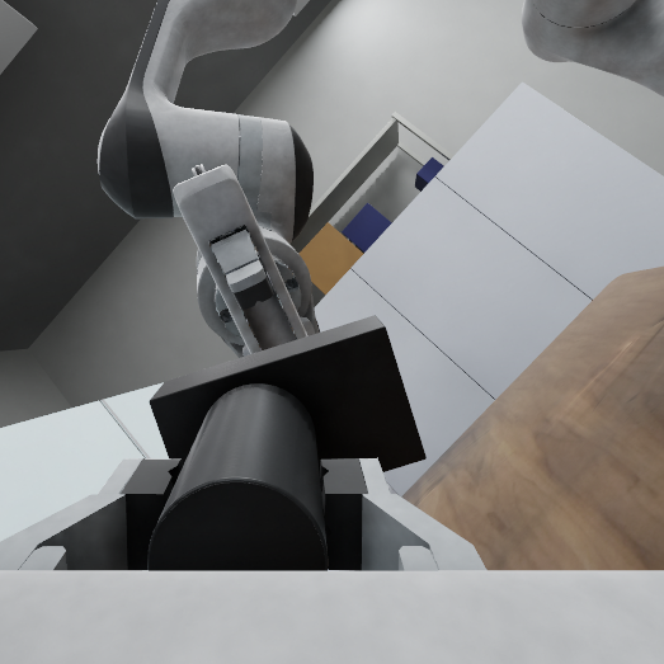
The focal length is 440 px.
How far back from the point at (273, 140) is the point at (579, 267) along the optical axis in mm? 1002 mm
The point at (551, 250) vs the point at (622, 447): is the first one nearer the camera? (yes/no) No
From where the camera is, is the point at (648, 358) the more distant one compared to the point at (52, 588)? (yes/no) Yes
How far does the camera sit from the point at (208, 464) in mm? 98 mm
